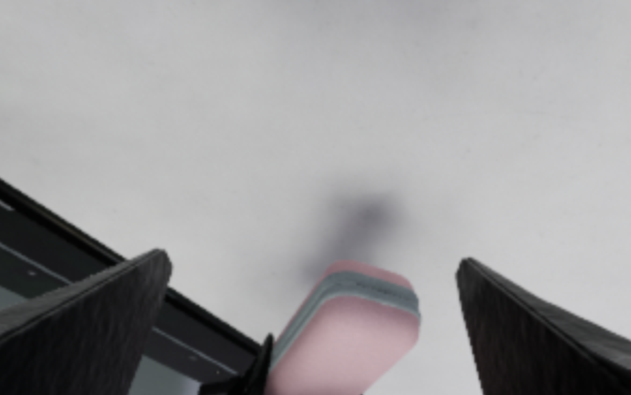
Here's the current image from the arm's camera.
Which is further into the scene, the spot at pixel [232, 37] or the spot at pixel [277, 361]? Answer in JSON. Answer: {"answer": "spot at pixel [277, 361]"}
Along the viewing direction, how far away is the spot at pixel [563, 363]? Measure in cm. Answer in JSON. Answer: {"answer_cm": 8.2}
Is the camera more than 10 centimeters away from the pink case located at [305, 366]? Answer in JSON. Answer: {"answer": true}
nearer the camera? the spot at pixel [608, 205] or the spot at pixel [541, 273]
Answer in JSON. Answer: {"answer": "spot at pixel [608, 205]"}
What's the camera's distance to the spot at pixel [282, 28]? Measure in cm. Answer in JSON. Answer: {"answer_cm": 24.8}
